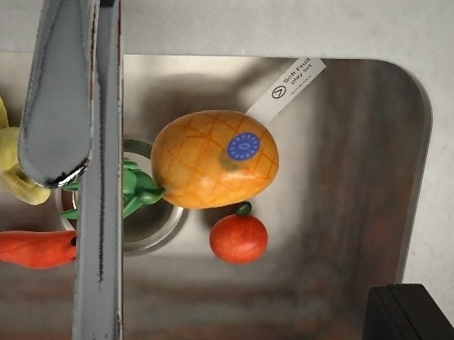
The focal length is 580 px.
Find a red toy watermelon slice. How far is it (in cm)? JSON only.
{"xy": [24, 246], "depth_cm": 48.2}
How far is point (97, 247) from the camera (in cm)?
22.0
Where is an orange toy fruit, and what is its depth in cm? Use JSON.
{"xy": [193, 176], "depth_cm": 42.7}
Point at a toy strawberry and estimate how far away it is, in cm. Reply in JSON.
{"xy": [227, 240], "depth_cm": 48.9}
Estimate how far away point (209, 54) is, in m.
0.322
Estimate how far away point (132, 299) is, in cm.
54.3
